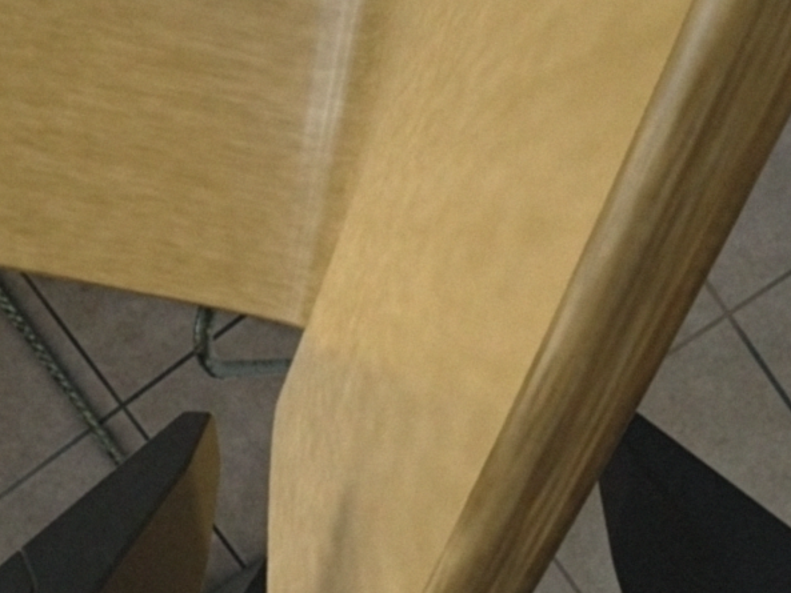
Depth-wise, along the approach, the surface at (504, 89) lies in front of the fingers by 0.01 m.
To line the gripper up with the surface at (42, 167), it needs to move 0.19 m to the left.
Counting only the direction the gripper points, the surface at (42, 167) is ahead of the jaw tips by 0.35 m.
